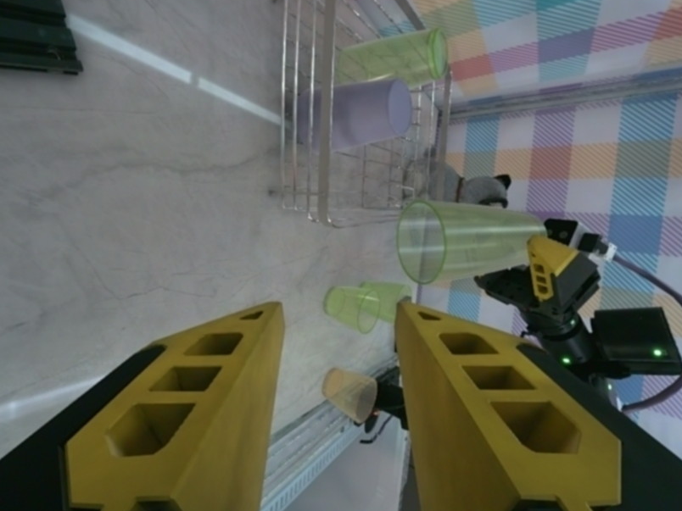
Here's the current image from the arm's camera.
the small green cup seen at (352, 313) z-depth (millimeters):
465
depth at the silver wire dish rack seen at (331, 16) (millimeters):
262
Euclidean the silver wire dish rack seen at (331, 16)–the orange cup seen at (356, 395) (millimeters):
522
